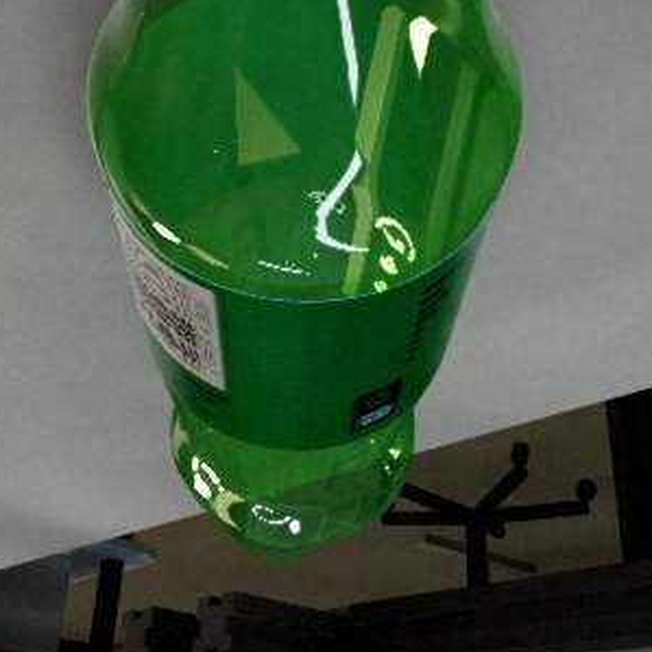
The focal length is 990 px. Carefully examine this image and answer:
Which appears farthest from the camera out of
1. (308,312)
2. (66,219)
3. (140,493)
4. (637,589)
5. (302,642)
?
(302,642)

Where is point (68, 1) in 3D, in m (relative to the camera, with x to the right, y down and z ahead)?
(-0.046, -0.058, 0.170)

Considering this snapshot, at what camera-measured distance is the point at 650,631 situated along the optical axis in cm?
40.4

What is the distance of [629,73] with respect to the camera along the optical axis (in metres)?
0.183

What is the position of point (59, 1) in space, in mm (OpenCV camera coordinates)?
(-47, -58, 170)

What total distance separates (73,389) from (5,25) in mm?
181

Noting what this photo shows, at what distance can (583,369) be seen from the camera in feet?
1.002

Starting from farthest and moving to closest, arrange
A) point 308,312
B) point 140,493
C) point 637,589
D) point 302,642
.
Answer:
point 302,642, point 140,493, point 637,589, point 308,312

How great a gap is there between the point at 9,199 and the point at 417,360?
0.376ft

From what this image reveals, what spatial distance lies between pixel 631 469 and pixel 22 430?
38.4 centimetres

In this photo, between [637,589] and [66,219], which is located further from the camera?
[637,589]

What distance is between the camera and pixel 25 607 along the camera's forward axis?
66.98 inches

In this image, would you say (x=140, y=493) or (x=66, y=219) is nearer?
(x=66, y=219)

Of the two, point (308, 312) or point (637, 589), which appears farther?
point (637, 589)

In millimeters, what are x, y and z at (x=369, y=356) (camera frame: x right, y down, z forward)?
(7, 5, 154)

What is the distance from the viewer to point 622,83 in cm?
18.5

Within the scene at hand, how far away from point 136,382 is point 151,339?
6.15 inches

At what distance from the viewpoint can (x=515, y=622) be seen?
0.457 m

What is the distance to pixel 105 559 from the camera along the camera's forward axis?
1804mm

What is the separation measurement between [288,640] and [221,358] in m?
0.379

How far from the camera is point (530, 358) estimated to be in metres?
0.300

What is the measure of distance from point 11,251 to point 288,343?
0.437ft

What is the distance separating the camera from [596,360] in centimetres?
29.9
